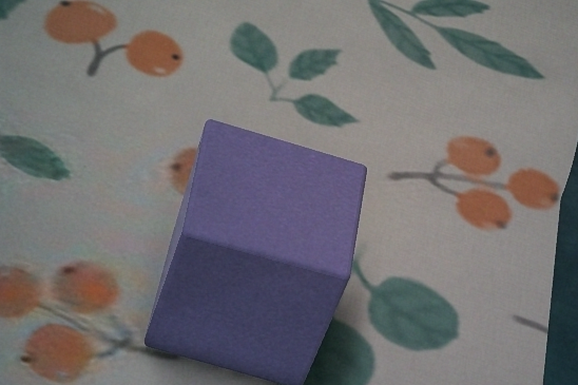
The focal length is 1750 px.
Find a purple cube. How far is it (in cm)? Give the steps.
Position in the image: (246, 310)
Opposite edges: (227, 369), (294, 143)
Apparent size = √((294 − 227)² + (369 − 143)²) = 236 px
True size ≈ 7.2 cm
Depth = focal length × true size ÷ apparent size = 1750 × 7.2 ÷ 236 = 53.4 cm
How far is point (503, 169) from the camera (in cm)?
64.5
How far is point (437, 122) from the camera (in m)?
0.65
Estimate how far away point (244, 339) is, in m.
0.53
